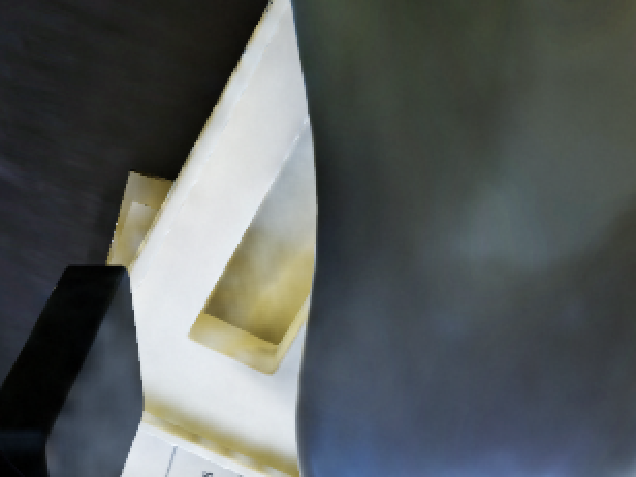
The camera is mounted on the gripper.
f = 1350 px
Estimate how far the point at (157, 467) lies from the point at (54, 428) in the physical scene. Give it in inches. Round it. Spell it out.
eight inches
What's the camera's distance to the point at (157, 467)? Give it in inches. Round it. Spell it out.
thirteen inches
Estimate the distance between the camera and the point at (71, 83). Give it in inches. Round it. Spell it out.
eleven inches
how far between the point at (71, 83) and the point at (438, 267)
Give it in inches. Round it. Spell it out.
four inches
Camera-to-point at (438, 267) range? Give it in inches. Round it. Spell it out.
nine inches
please estimate depth for the point at (314, 370)
Give it in inches. Round it. Spell it out.
ten inches
Is the point at (54, 428) in excess of 10 inches from the lens? True or false?
false
